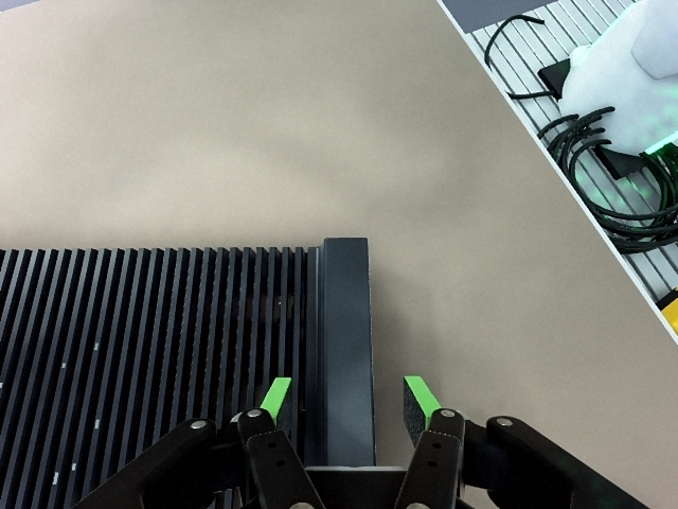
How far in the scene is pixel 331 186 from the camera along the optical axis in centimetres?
23.8

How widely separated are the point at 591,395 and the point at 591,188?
0.919ft

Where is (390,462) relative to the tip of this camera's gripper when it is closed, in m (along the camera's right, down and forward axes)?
(0.026, 0.049, 0.021)

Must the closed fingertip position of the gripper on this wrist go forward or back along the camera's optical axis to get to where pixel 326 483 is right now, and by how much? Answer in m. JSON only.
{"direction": "back", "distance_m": 0.082}

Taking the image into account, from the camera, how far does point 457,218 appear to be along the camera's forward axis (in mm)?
231

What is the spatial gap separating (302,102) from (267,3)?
0.111 m

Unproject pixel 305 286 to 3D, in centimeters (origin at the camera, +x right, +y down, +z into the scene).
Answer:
(-2.1, 2.1, 20.5)

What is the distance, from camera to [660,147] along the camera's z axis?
0.366 meters

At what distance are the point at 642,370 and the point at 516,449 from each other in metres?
0.171

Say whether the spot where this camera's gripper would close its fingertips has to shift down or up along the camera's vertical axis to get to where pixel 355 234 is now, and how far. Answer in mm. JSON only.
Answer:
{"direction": "up", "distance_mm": 88}

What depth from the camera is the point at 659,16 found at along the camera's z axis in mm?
289

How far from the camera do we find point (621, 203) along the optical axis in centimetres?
37.2

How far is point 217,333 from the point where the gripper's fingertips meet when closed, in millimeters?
82

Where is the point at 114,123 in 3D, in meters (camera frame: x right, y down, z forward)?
(-0.177, -0.103, 0.251)

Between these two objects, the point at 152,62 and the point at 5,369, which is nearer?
the point at 5,369

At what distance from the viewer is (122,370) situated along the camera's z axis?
0.178 metres

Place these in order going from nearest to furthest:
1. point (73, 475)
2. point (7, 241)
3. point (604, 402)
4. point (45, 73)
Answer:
point (73, 475), point (604, 402), point (7, 241), point (45, 73)

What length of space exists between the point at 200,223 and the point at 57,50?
0.687 ft

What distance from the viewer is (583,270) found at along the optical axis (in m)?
0.221

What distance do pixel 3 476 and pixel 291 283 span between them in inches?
7.05

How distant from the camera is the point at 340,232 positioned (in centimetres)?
22.8

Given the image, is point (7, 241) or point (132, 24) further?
point (132, 24)

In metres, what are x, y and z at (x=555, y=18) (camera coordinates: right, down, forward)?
(0.303, -0.329, 0.446)

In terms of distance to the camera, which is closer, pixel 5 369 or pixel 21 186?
pixel 5 369

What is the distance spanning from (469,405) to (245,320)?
147 millimetres

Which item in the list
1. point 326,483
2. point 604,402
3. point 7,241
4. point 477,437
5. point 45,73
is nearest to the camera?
point 326,483

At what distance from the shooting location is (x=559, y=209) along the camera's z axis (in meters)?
0.233
